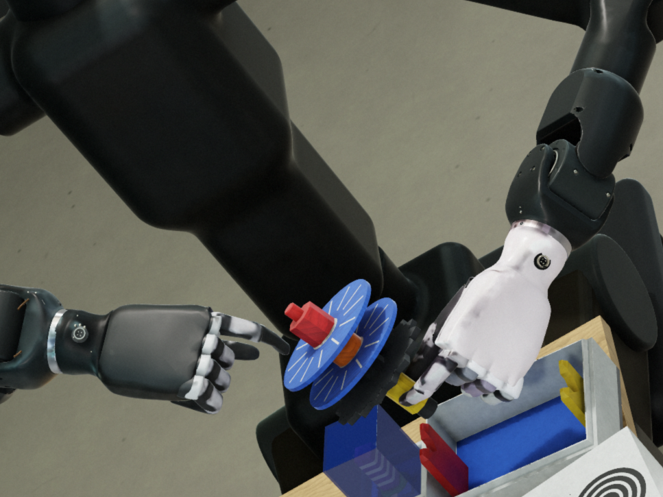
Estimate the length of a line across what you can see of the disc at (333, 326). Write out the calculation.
Physical size ≈ 11.1 cm
Edge pixels: (288, 389), (366, 281)
Apparent size = √((366 − 288)² + (389 − 281)²) = 133 px
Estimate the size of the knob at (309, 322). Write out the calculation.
Physical size ≈ 4.1 cm
Edge pixels: (287, 307), (327, 335)
Apparent size = √((327 − 287)² + (335 − 307)²) = 49 px
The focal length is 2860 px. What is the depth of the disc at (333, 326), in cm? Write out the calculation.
Distance = focal length × physical size ÷ apparent size = 2860 × 11.1 ÷ 133 = 238.7 cm
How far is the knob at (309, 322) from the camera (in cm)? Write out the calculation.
Distance = focal length × physical size ÷ apparent size = 2860 × 4.1 ÷ 49 = 239.3 cm
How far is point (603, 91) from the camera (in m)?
2.437
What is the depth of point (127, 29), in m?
2.628
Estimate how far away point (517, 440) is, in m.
2.517
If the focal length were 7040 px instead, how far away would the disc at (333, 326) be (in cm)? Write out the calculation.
Distance = focal length × physical size ÷ apparent size = 7040 × 11.1 ÷ 133 = 587.5 cm
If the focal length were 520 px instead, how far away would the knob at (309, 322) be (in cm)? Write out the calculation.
Distance = focal length × physical size ÷ apparent size = 520 × 4.1 ÷ 49 = 43.5 cm
